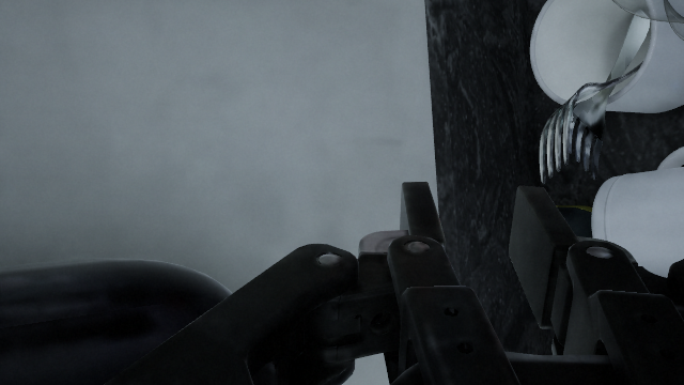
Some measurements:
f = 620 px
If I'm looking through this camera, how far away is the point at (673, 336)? about 0.093 meters
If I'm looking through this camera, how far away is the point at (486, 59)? about 0.453 meters
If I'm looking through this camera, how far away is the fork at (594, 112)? about 0.330 meters
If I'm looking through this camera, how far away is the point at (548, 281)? about 0.138 meters
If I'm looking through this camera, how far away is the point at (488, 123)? about 0.450 meters
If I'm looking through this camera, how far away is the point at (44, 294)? about 0.183 meters
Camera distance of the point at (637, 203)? about 0.359 meters
